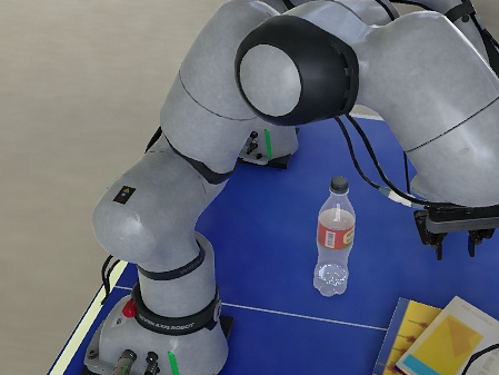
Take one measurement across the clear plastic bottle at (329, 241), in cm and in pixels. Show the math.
True size ≈ 6.4 cm
Edges: (316, 240), (353, 243)
Apparent size = √((353 - 316)² + (243 - 240)²) = 37 px
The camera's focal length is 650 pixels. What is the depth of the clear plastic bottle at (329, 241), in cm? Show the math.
Distance = focal length · true size / apparent size = 650 · 6.4 / 37 = 112.4 cm
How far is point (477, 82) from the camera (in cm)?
56.9
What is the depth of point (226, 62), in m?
0.679
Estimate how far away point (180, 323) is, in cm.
94.1
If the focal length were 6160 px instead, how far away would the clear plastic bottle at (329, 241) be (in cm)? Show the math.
Distance = focal length · true size / apparent size = 6160 · 6.4 / 37 = 1065.5 cm
